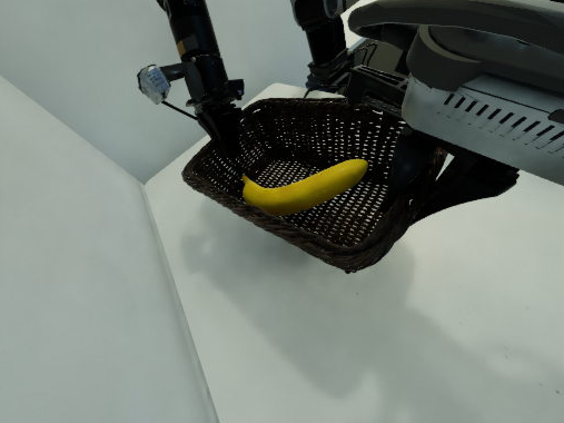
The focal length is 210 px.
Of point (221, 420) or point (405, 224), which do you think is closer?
point (405, 224)

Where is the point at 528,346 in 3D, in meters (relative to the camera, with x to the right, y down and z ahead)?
(0.237, 0.130, 0.201)

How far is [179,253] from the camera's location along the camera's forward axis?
452mm

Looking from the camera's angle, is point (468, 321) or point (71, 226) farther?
point (71, 226)

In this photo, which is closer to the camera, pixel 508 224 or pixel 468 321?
pixel 468 321

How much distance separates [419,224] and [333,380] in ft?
0.764

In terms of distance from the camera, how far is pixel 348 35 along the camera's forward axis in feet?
3.316

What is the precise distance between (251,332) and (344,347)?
130mm

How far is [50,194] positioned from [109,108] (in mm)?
412

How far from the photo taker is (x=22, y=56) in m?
0.478

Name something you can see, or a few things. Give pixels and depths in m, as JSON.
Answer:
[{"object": "yellow banana", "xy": [336, 179], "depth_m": 0.256}]

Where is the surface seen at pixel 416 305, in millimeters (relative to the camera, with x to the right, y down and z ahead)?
(161, 113, 250)

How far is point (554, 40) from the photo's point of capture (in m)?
0.041

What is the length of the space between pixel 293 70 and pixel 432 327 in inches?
37.43

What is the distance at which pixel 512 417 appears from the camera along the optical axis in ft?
0.596

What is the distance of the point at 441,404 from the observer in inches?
7.89

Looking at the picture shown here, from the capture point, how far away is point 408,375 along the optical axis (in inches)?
8.64

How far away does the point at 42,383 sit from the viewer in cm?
16.4
